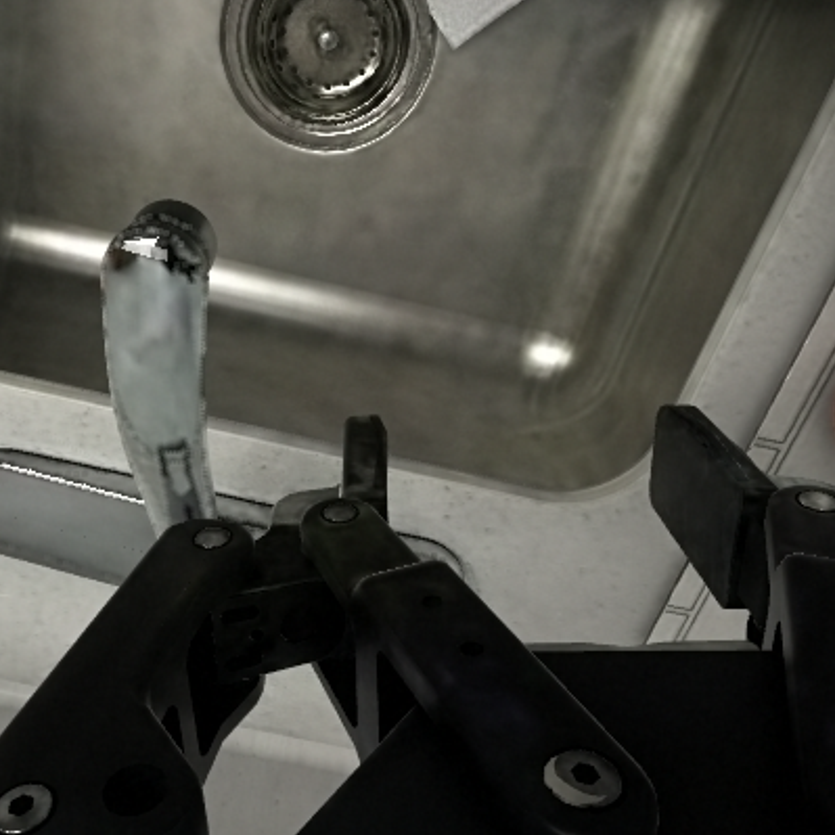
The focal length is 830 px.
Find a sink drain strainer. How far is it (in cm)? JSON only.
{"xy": [325, 55], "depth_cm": 47.9}
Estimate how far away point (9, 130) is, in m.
0.476
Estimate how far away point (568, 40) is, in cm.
43.8
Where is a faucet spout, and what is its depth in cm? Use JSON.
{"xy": [158, 411], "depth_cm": 21.7}
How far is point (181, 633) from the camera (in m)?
0.100
